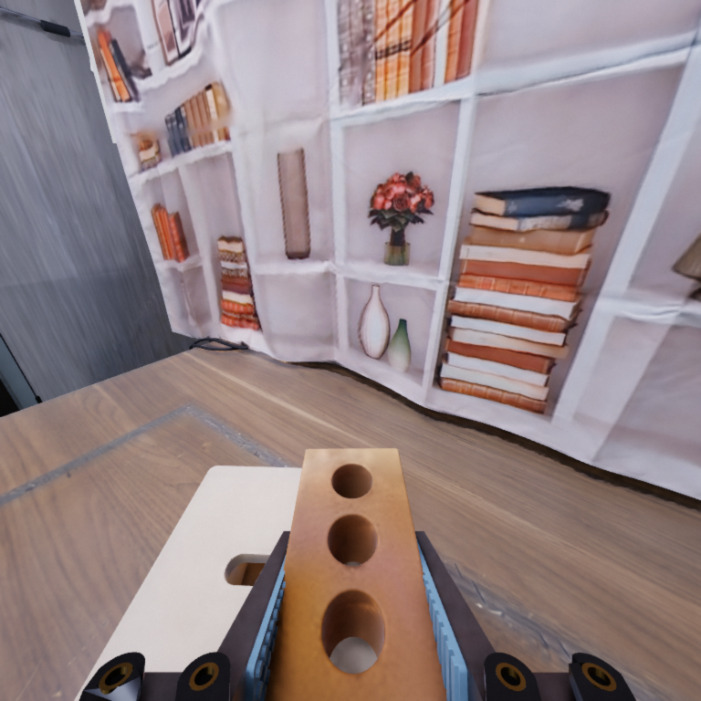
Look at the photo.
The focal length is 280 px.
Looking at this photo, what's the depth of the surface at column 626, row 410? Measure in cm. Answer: It's roughly 31.1 centimetres from the lens.
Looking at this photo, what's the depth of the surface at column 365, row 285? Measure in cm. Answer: It's roughly 45.9 centimetres from the lens.
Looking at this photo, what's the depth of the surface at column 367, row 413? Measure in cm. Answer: It's roughly 47.1 centimetres from the lens.
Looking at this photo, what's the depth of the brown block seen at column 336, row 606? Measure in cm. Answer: It's roughly 10.4 centimetres from the lens.
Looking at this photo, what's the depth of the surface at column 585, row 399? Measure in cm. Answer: It's roughly 33.3 centimetres from the lens.
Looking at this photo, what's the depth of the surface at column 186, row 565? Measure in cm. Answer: It's roughly 16.9 centimetres from the lens.
